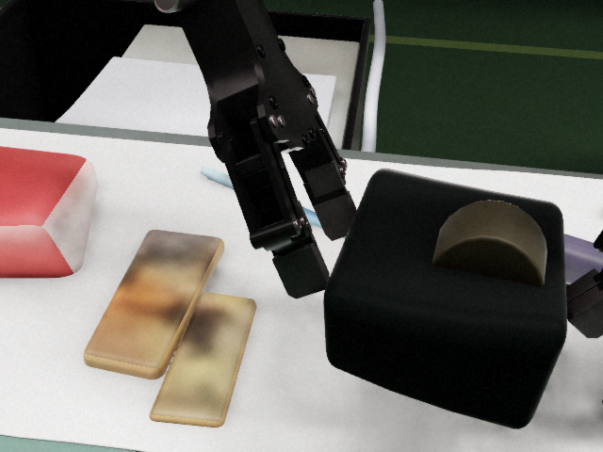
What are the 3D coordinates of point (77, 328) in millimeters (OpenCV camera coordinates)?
(-120, 55, 437)

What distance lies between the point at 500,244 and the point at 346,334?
69 mm

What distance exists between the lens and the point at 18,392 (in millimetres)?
400

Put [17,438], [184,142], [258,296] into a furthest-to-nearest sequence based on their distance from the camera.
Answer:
[184,142] > [258,296] > [17,438]

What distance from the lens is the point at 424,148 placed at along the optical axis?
6.514 feet

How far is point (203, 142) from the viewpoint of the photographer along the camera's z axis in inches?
23.46

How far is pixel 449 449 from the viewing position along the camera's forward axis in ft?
1.257

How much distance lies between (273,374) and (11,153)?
231 mm

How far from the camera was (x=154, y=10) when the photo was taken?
98.3cm

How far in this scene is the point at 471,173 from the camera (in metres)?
0.572

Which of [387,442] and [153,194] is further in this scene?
[153,194]

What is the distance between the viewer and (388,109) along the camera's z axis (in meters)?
2.133

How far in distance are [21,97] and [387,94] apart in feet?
4.377

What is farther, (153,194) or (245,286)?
(153,194)

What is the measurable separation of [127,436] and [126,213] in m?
0.178

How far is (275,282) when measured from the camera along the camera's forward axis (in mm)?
473

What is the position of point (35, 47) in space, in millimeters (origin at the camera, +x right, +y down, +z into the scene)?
(-337, -226, 1033)
